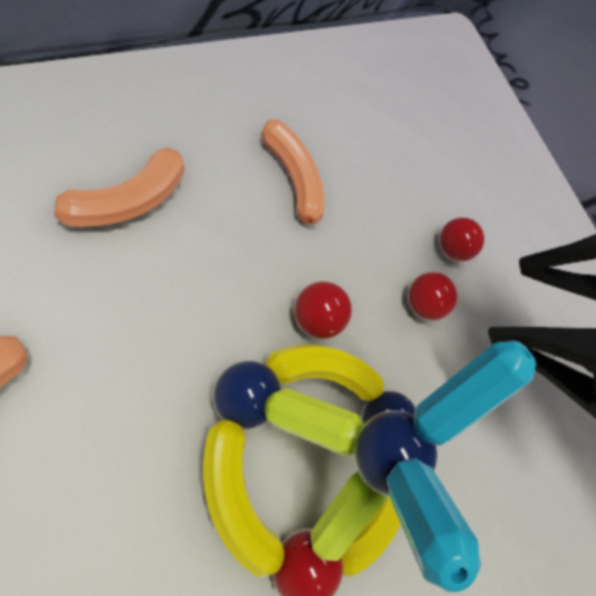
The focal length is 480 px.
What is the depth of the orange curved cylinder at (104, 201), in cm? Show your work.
Physical span ≈ 7.1 cm
Opposite edges: (60, 221), (185, 166)
Apparent span = √((185 − 60)² + (221 − 166)²) = 137 px
Depth = focal length × physical span / apparent span = 480 × 7.1 / 137 = 24.9 cm
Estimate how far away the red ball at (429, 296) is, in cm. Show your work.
Physical span ≈ 3.4 cm
Opposite edges: (407, 296), (457, 296)
Apparent span = 457 − 407 = 50 px
Depth = focal length × physical span / apparent span = 480 × 3.4 / 50 = 32.6 cm
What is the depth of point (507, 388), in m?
0.17
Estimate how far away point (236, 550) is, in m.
0.22
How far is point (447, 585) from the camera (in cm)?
13.4
